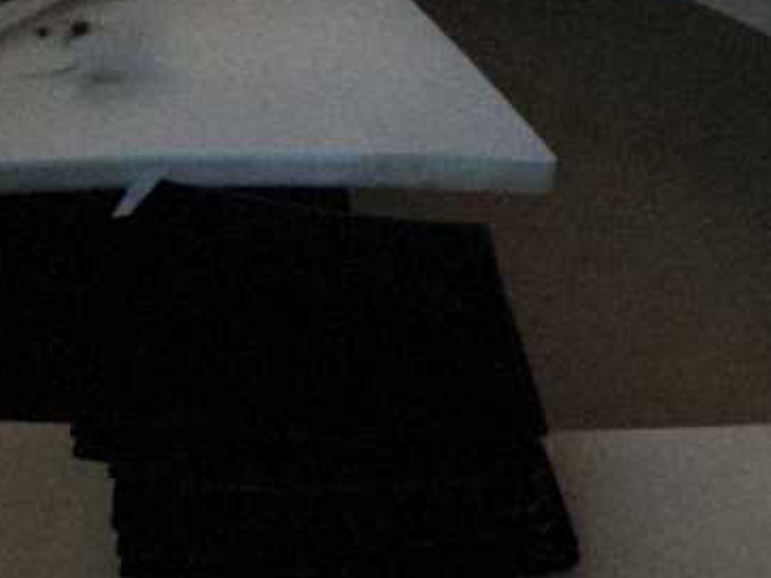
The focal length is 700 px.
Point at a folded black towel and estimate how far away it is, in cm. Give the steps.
Location: (287, 285)
Edge pixels: (108, 268), (522, 341)
Size in pixels = sqrt((522 - 108)^2 + (341 - 268)^2) = 420 px
Physical size ≈ 14.4 cm
Depth = focal length * physical size / size in pixels = 700 * 14.4 / 420 = 24.0 cm
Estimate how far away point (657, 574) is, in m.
0.26
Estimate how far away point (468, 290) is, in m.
0.26
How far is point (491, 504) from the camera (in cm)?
21.5
